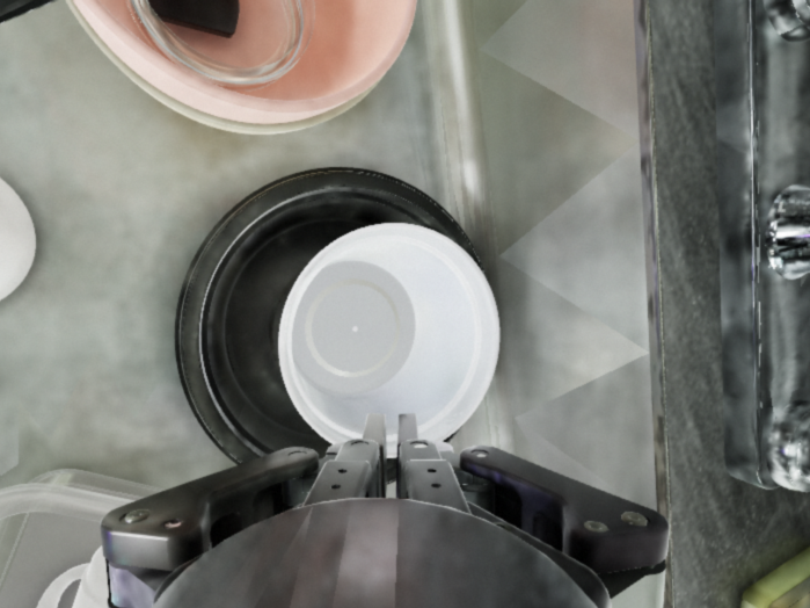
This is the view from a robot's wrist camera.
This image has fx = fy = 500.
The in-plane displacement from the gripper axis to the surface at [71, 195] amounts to 17 cm left and 10 cm up.
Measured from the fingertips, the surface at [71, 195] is 21 cm away.
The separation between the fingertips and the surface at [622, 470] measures 14 cm.
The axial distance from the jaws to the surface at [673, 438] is 3 cm.
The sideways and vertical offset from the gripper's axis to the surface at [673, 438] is 13 cm right and 1 cm down.
